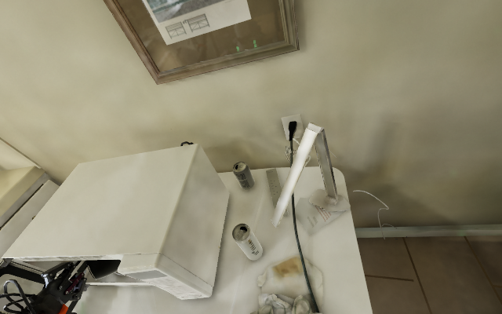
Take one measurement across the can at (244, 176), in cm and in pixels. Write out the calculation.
Physical span: about 12.4 cm
Endpoints: (237, 162), (250, 188)
Span in pixels = sqrt((250 - 237)^2 + (188 - 162)^2) = 29 px
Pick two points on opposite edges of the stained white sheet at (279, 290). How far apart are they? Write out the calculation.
Physical span: about 14.3 cm
Endpoints: (258, 297), (306, 283)
Span in pixels = sqrt((306 - 258)^2 + (297 - 283)^2) = 50 px
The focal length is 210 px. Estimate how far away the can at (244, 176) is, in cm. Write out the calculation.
Depth = focal length * physical span / span in pixels = 210 * 12.4 / 29 = 89.8 cm
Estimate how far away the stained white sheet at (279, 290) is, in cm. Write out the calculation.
Depth = focal length * physical span / span in pixels = 210 * 14.3 / 50 = 60.1 cm
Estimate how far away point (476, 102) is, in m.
0.671
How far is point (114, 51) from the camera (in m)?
0.664
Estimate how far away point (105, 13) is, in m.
0.589
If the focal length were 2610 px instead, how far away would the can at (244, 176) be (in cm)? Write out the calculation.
Depth = focal length * physical span / span in pixels = 2610 * 12.4 / 29 = 1116.0 cm
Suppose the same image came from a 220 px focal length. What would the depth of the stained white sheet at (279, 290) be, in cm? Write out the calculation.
Depth = focal length * physical span / span in pixels = 220 * 14.3 / 50 = 62.9 cm
